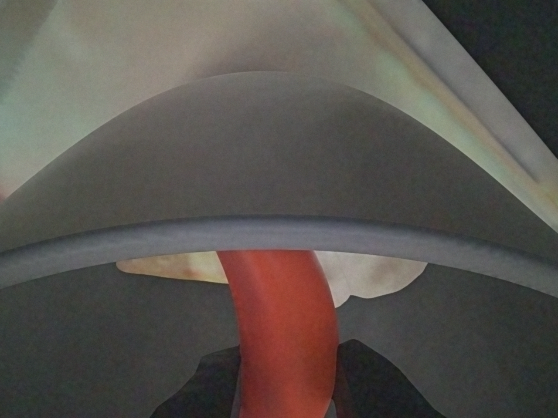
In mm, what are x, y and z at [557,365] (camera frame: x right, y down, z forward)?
(54, 30, 88)

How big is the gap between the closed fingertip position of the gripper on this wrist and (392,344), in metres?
0.058

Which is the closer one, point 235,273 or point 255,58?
point 235,273

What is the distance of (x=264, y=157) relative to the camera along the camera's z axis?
45 millimetres

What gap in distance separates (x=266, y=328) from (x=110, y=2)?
0.330ft

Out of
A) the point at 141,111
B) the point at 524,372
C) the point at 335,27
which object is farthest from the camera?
the point at 335,27

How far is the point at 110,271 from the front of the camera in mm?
139

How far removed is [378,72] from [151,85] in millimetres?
69

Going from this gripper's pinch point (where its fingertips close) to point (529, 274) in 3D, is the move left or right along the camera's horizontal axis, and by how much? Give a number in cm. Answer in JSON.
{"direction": "right", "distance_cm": 1.8}

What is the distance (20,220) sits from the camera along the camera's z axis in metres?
0.041

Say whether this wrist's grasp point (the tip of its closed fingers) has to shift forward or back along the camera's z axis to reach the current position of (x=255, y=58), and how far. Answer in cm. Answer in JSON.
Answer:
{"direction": "forward", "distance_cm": 3.3}

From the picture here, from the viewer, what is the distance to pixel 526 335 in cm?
9.8

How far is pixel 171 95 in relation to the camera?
7.9cm

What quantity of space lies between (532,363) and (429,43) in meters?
0.084

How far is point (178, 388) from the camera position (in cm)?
14.5

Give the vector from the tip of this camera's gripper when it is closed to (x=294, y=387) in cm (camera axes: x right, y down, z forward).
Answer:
(0.1, 0.4, -1.2)

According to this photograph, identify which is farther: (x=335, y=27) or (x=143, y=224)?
(x=335, y=27)

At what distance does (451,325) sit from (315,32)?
92 millimetres

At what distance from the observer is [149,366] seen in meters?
0.143

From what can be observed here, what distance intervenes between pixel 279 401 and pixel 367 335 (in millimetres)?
69

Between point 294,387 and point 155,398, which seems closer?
point 294,387

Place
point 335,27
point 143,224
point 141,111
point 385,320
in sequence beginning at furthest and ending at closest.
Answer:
point 385,320, point 335,27, point 141,111, point 143,224

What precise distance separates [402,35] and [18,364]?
12.5 centimetres

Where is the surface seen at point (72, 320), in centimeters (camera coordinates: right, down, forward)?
(-5.6, 3.0, 12.3)

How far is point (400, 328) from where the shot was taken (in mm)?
145

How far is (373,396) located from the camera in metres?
0.077

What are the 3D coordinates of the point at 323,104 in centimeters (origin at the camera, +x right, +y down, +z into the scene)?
(0.7, -1.5, 6.6)
